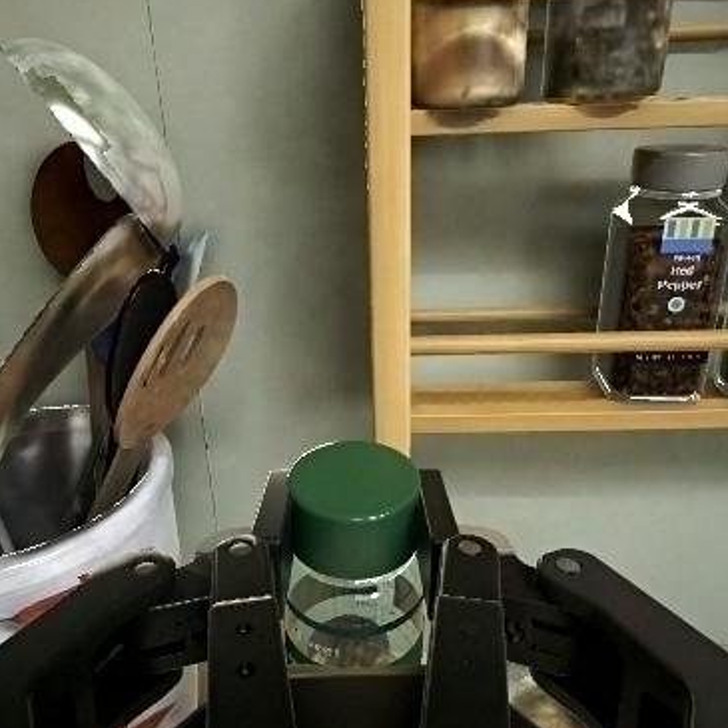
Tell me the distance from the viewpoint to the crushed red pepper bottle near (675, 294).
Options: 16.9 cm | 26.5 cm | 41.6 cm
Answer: 26.5 cm
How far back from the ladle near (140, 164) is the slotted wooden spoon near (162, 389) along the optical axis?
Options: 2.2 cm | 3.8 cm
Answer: 3.8 cm
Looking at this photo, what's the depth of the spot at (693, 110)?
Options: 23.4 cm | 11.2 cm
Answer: 23.4 cm
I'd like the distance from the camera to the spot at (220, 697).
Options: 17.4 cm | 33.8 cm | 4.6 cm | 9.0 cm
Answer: 9.0 cm
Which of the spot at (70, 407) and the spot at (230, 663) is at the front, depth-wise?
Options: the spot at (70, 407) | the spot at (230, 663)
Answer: the spot at (230, 663)
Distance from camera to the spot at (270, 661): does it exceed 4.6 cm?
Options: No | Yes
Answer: Yes
